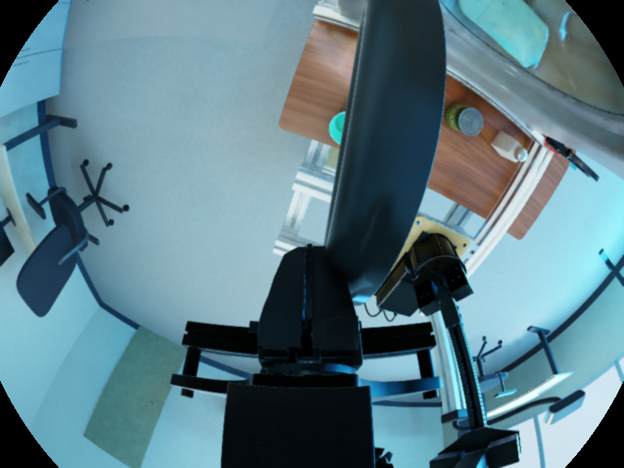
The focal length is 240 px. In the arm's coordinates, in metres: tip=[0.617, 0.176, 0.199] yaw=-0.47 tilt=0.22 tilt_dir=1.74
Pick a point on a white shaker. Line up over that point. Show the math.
White shaker: pixel (510, 153)
Spot straight below the gripper: (333, 140)
Gap right in the image ≈ 0.300 m
Gap up in the image ≈ 0.023 m (measured parallel to the ground, though from here the point appears below the landing spot)
Image right, in the arm's axes = (cos(yaw), sin(yaw)) = (cos(-0.47), sin(-0.47)) = (0.892, -0.453)
Image up, in the arm's axes = (-sin(yaw), cos(yaw)) = (0.453, 0.892)
Move = gap right · image right + gap up · image up = 0.300 · (0.892, -0.453) + 0.023 · (0.453, 0.892) = (0.278, -0.115) m
Goal = tip + move = (0.617, 0.176) + (0.278, -0.115) = (0.895, 0.061) m
Distance to move = √(0.278² + (-0.115)²) = 0.301 m
Already lined up (within 0.02 m)? 0.301 ≥ 0.02, so no
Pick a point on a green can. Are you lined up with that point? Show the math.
Green can: pixel (473, 117)
Spot straight below the gripper: (333, 140)
Gap right in the image ≈ 0.209 m
Gap up in the image ≈ 0.063 m
Image right, in the arm's axes = (cos(yaw), sin(yaw)) = (cos(-0.47), sin(-0.47)) = (0.892, -0.453)
Image up, in the arm's axes = (-sin(yaw), cos(yaw)) = (0.453, 0.892)
Move = gap right · image right + gap up · image up = 0.209 · (0.892, -0.453) + 0.063 · (0.453, 0.892) = (0.215, -0.038) m
Goal = tip + move = (0.617, 0.176) + (0.215, -0.038) = (0.832, 0.138) m
Distance to move = √(0.215² + (-0.038)²) = 0.218 m
Lined up (within 0.02 m)? 0.218 ≥ 0.02, so no
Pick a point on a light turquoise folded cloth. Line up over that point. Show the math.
Light turquoise folded cloth: pixel (483, 26)
Spot straight below the gripper: (333, 140)
Gap right in the image ≈ 0.172 m
Gap up in the image ≈ 0.185 m
Image right, in the arm's axes = (cos(yaw), sin(yaw)) = (cos(-0.47), sin(-0.47)) = (0.892, -0.453)
Image up, in the arm's axes = (-sin(yaw), cos(yaw)) = (0.453, 0.892)
Move = gap right · image right + gap up · image up = 0.172 · (0.892, -0.453) + 0.185 · (0.453, 0.892) = (0.237, 0.087) m
Goal = tip + move = (0.617, 0.176) + (0.237, 0.087) = (0.854, 0.263) m
Distance to move = √(0.237² + 0.087²) = 0.252 m
Already lined up (within 0.02 m)? 0.252 ≥ 0.02, so no
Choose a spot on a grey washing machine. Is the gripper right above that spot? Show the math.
Grey washing machine: pixel (536, 110)
Spot straight below the gripper: (333, 140)
Gap right in the image ≈ 0.276 m
Gap up in the image ≈ 0.103 m
Image right, in the arm's axes = (cos(yaw), sin(yaw)) = (cos(-0.47), sin(-0.47)) = (0.892, -0.453)
Image up, in the arm's axes = (-sin(yaw), cos(yaw)) = (0.453, 0.892)
Move = gap right · image right + gap up · image up = 0.276 · (0.892, -0.453) + 0.103 · (0.453, 0.892) = (0.293, -0.033) m
Goal = tip + move = (0.617, 0.176) + (0.293, -0.033) = (0.910, 0.143) m
Distance to move = √(0.293² + (-0.033)²) = 0.295 m
Lined up (within 0.02 m)? 0.295 ≥ 0.02, so no
